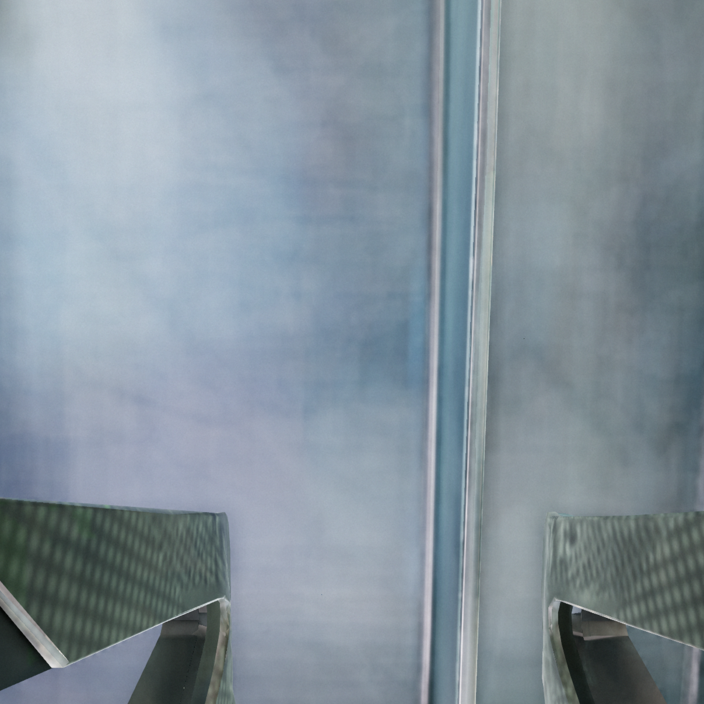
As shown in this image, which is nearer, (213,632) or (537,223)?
(213,632)

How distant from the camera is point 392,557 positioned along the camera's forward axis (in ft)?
0.40

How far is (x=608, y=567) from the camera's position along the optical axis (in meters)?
0.06

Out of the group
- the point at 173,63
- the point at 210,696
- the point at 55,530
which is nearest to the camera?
the point at 55,530

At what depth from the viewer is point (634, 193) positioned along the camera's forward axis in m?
0.11

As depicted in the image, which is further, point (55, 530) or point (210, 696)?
point (210, 696)

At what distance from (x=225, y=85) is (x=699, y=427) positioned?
9.5 cm

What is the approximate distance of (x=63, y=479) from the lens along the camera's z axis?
12.1cm

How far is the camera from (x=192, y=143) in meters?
0.11

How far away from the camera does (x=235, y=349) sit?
4.64 inches

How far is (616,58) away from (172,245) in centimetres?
7.6

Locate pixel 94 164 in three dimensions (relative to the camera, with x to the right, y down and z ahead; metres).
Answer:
(-0.042, -0.030, 0.115)

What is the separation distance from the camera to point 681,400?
0.382 feet

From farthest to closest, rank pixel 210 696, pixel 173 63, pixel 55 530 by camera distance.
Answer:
pixel 173 63
pixel 210 696
pixel 55 530

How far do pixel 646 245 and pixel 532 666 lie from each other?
0.243ft

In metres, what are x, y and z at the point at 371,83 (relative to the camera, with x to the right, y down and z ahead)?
(0.003, -0.043, 0.112)

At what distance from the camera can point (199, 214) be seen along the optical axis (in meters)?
0.12

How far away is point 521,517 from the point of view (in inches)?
4.73

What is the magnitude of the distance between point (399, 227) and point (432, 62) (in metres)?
0.03

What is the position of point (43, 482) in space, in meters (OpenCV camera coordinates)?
(-0.053, 0.022, 0.121)

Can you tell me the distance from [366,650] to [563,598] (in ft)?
0.20

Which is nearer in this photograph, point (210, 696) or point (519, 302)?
point (210, 696)

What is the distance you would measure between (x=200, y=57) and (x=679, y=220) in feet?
0.27
